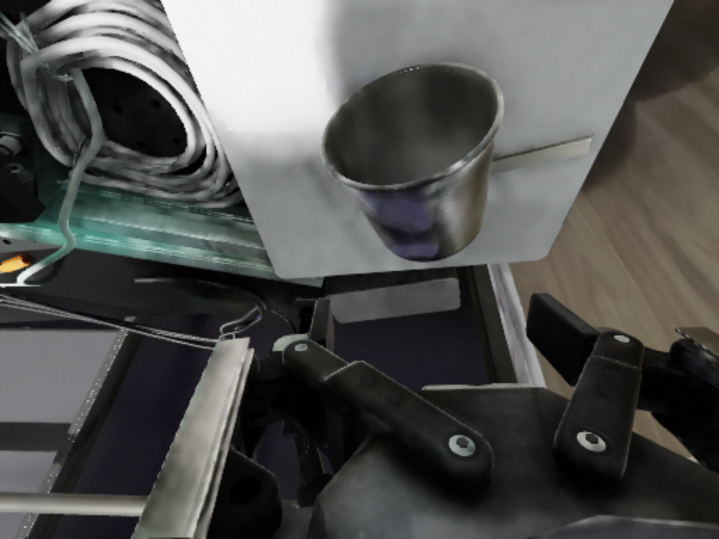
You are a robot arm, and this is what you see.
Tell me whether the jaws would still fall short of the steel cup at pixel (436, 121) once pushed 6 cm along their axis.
No
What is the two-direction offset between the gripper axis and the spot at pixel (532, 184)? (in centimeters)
Aligning the claw with the spot at pixel (532, 184) in the gripper frame takes 7.2 cm to the right and 4.8 cm up.
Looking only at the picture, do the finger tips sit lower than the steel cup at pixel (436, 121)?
Yes.
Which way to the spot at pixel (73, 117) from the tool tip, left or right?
Looks like left.
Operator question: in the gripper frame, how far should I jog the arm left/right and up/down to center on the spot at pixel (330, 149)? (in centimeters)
The sideways and vertical offset from the gripper's axis to the spot at pixel (330, 149) is 4.4 cm to the left and 6.9 cm up.
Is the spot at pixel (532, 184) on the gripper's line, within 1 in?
No
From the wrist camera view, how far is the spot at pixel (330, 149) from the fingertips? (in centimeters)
Distance is 8.2 cm.
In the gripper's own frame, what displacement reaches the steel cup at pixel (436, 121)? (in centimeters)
Shift 0.6 cm to the right, 8.2 cm up and 3.2 cm forward.
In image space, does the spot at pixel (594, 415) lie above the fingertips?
No.
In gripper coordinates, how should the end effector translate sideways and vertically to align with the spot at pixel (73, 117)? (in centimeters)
Aligning the claw with the spot at pixel (73, 117) in the tool frame takes 20.5 cm to the left and 8.6 cm up.
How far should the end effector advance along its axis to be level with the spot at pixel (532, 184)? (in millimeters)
The spot at pixel (532, 184) is 58 mm ahead.
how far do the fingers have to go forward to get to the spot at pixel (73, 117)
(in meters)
Approx. 0.084 m.
